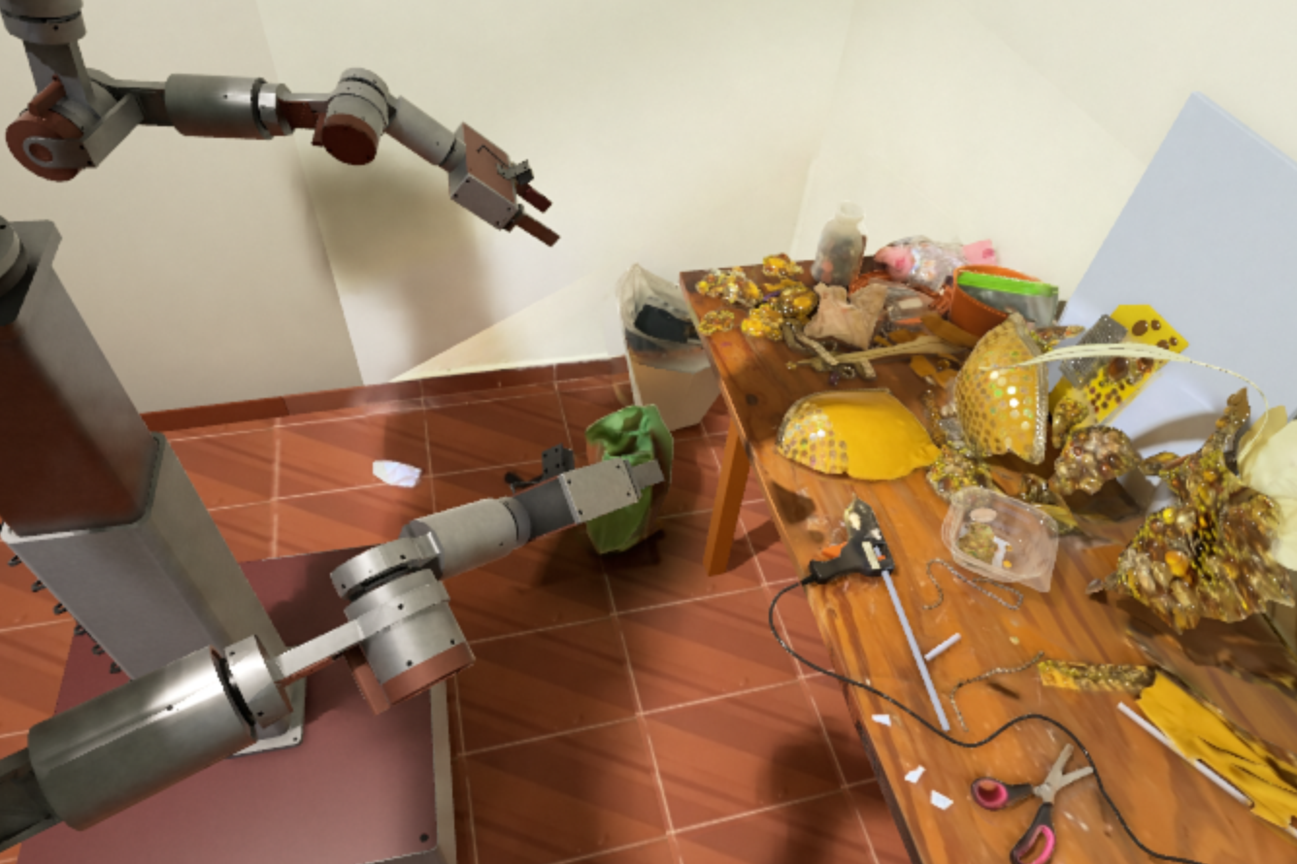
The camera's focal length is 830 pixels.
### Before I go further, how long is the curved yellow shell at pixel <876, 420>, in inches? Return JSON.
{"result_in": 8.5}

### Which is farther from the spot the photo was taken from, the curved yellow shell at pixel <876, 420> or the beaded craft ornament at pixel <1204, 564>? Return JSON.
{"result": "curved yellow shell"}

